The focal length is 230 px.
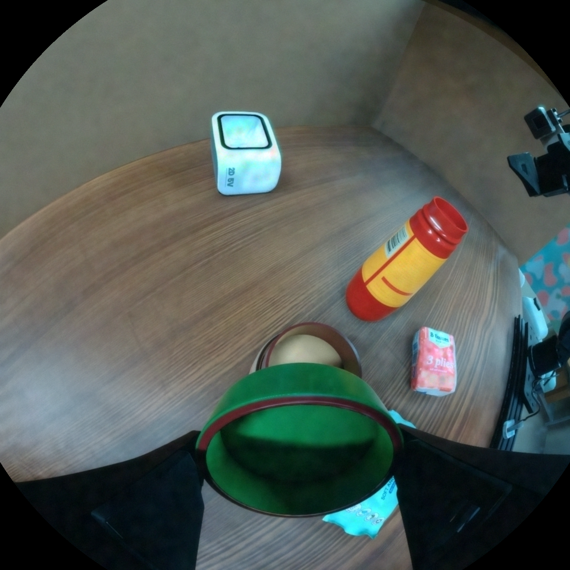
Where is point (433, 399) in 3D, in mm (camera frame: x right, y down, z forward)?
(180, 139, 216)

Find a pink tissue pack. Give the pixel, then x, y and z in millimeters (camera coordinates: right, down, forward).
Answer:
(429,359), at (159, 82, 212)

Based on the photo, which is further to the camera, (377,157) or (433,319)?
(377,157)

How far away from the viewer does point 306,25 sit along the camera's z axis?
26.2cm

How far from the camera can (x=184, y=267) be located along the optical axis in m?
0.23

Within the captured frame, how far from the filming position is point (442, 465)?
3.8 centimetres

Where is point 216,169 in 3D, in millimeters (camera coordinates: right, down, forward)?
(-94, -158, 279)

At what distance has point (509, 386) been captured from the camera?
0.803 feet

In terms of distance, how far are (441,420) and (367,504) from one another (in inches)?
5.94

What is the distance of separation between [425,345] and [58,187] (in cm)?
58.1

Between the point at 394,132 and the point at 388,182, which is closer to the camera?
the point at 388,182

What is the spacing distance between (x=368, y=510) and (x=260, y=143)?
44.8 cm

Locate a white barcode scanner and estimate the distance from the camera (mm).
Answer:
[251, 157], 272 mm

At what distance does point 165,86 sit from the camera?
24.3cm

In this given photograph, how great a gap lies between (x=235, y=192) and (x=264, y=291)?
0.16 metres

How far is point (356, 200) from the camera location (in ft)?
1.23

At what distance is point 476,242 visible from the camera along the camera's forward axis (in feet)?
1.52

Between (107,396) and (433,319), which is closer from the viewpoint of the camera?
(107,396)

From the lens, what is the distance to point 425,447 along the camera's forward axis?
45mm
